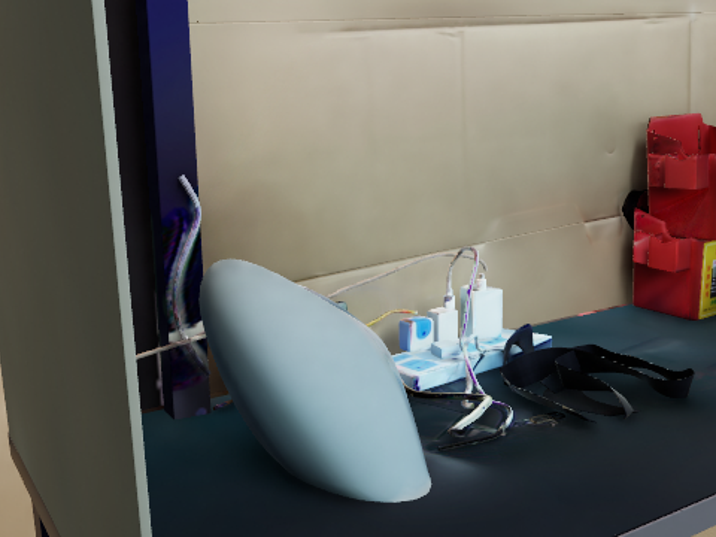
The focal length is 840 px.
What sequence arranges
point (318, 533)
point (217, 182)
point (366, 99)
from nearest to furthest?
point (318, 533) < point (217, 182) < point (366, 99)

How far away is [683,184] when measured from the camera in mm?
1113

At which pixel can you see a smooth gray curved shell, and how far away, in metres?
(291, 381), 0.711 metres

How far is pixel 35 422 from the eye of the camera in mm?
688

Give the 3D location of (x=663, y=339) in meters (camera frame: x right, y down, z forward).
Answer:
(0.396, 0.092, 1.093)

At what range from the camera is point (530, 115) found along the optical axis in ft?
3.628

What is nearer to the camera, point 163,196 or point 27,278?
point 27,278

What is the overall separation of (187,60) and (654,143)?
0.684 meters

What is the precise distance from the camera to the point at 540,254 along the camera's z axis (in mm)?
1162

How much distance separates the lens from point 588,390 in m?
0.897

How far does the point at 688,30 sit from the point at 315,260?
0.686m

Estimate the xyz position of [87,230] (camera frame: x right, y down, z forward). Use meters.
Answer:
(-0.142, -0.020, 0.438)

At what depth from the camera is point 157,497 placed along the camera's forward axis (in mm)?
712

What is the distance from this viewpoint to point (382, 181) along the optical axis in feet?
3.305

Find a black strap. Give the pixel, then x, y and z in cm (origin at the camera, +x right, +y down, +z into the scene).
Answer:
(579, 367), at (24.8, 11.1, 94.3)

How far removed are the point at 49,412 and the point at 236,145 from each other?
387 millimetres

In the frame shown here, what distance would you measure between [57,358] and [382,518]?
0.932 ft

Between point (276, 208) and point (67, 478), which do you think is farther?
point (276, 208)

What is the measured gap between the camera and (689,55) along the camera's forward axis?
1.249m

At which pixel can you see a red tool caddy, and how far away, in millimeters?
(688,200), 1143 millimeters
